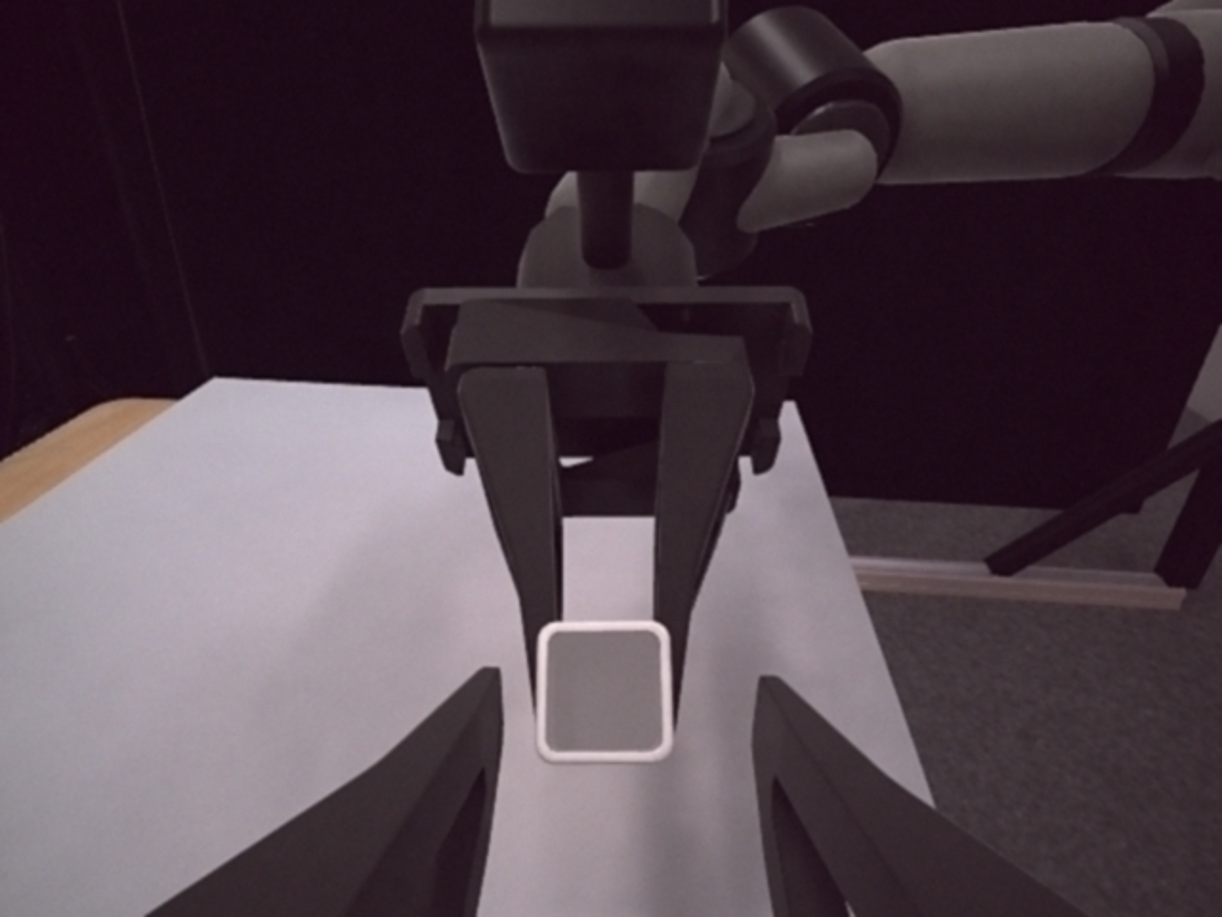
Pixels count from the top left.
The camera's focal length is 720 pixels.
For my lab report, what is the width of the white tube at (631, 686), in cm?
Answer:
Best guess: 1.9 centimetres.
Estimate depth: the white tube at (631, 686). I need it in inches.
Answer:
It's 4.6 inches away.
